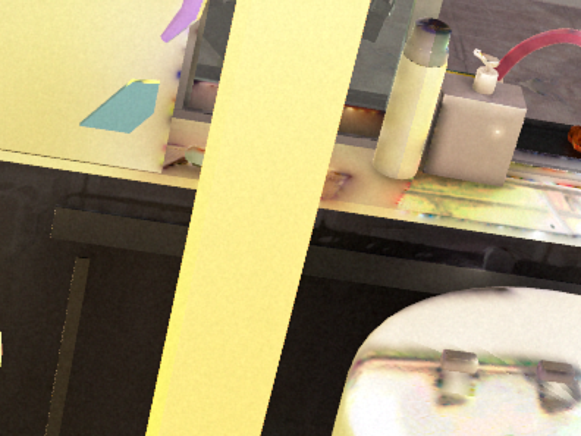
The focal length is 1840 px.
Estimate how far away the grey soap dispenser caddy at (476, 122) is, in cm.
244.9
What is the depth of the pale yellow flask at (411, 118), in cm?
232.0
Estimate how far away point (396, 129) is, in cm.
235.9
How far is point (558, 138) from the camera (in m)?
3.145
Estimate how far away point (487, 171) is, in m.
2.430
